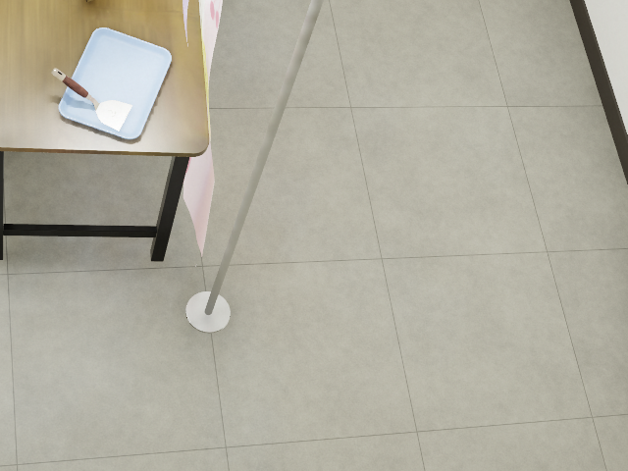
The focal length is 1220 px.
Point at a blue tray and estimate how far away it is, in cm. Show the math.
Position in the image: (146, 65)
Edge pixels: (76, 67), (154, 99)
Size in pixels = sqrt((154 - 76)**2 + (99 - 67)**2) = 84 px
Actual size ~ 22.2 cm
Depth = focal length * actual size / size in pixels = 1220 * 22.2 / 84 = 322.4 cm
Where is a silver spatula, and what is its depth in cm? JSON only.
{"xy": [107, 115], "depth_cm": 316.6}
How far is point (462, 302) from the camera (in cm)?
401.0
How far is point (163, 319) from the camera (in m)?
3.742
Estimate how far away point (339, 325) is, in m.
3.868
